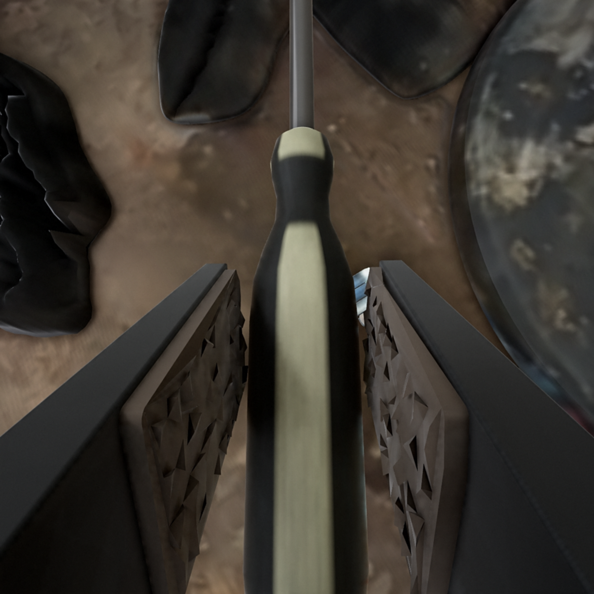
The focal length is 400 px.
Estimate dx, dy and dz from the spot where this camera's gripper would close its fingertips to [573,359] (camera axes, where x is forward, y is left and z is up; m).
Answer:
(0.050, -0.087, -0.014)

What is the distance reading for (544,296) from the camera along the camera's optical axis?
13.1 centimetres

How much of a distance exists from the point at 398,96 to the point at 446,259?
0.070 meters

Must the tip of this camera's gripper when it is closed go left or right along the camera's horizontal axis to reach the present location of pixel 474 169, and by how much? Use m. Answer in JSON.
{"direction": "right", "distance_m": 0.062}

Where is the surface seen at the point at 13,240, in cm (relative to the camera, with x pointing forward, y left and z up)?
(14.5, 10.2, 2.0)

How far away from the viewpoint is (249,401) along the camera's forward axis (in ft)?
0.227

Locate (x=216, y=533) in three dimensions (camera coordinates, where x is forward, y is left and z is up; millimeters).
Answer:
(139, 28, -81)

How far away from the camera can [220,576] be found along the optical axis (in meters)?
0.136

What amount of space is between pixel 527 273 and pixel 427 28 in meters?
0.103

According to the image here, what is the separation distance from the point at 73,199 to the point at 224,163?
59 mm

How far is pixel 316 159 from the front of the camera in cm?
7.9

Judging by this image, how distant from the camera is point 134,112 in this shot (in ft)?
0.558

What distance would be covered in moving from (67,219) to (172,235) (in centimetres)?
3.9

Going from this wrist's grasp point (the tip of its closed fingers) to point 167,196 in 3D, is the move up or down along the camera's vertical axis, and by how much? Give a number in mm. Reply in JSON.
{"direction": "up", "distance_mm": 46}

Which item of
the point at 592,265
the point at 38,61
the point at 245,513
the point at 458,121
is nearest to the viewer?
the point at 245,513

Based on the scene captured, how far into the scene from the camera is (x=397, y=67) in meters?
0.159

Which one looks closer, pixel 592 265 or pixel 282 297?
pixel 282 297

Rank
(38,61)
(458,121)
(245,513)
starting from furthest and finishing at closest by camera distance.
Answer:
(38,61) → (458,121) → (245,513)

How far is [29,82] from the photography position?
0.162 metres

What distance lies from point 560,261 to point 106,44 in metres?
0.201

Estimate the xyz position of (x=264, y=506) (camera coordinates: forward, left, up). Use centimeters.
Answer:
(6.1, 0.5, -3.2)

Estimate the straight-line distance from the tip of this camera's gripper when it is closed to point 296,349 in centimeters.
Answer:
1.4

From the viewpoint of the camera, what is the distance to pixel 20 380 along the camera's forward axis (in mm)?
152

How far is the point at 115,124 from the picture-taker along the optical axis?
170 mm

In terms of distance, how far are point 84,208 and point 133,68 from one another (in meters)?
0.069

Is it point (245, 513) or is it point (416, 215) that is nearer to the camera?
point (245, 513)

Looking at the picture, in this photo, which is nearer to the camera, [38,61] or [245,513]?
[245,513]
